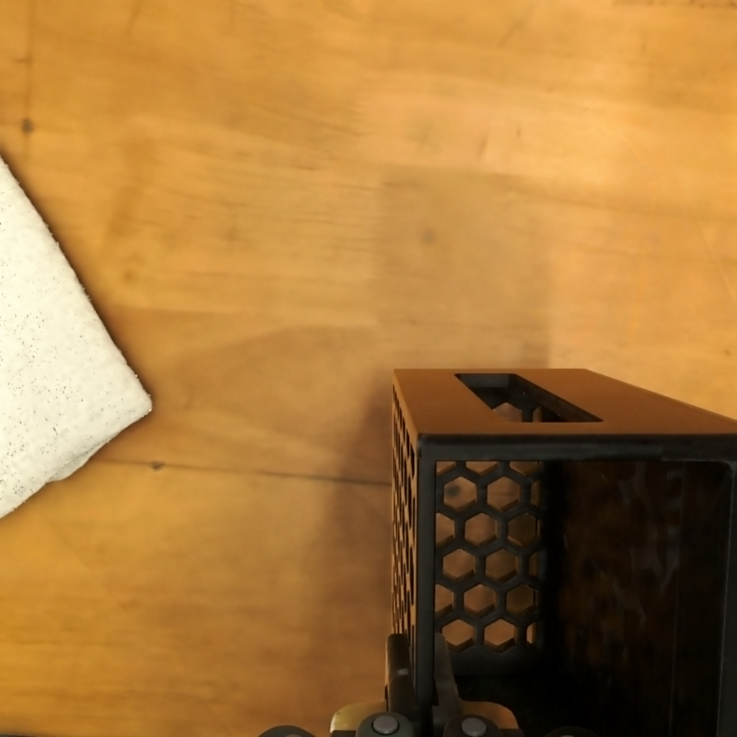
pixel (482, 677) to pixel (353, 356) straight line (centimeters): 15.1
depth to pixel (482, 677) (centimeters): 27.9
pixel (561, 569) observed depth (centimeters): 26.7
